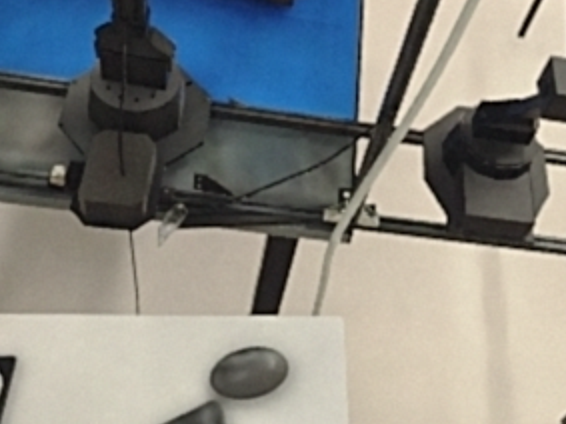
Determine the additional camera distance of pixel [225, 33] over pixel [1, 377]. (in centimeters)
Roughly 31.4 cm.

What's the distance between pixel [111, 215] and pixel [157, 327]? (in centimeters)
Roughly 15.7 cm.

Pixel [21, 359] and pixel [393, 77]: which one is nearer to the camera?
Pixel [393, 77].

